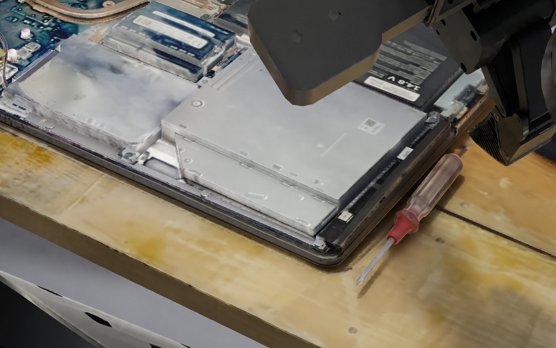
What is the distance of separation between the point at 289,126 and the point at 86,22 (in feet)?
0.582

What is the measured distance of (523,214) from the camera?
1.068 metres

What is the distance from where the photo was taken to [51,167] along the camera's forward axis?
1092 millimetres

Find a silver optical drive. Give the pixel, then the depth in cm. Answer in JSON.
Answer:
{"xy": [315, 170], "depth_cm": 105.9}

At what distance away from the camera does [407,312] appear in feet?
3.281

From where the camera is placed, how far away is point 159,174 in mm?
1072

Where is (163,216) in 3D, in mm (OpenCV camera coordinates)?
(-67, 25, 1059)

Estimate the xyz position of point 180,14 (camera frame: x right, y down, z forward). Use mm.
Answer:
(-63, -104, 1183)

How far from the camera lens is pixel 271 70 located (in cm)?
80.2

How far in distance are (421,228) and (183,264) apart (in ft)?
0.463

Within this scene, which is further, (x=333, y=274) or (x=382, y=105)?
(x=382, y=105)

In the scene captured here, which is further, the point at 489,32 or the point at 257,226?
the point at 257,226

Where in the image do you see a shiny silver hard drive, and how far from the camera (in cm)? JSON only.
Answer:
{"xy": [133, 89], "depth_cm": 112.3}

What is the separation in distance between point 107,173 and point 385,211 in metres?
0.169

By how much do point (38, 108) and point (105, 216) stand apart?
9.7 centimetres

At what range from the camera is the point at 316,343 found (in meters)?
0.980

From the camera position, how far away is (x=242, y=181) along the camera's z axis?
41.58 inches

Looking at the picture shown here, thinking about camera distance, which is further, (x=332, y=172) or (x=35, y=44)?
(x=35, y=44)

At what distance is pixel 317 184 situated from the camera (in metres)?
1.050
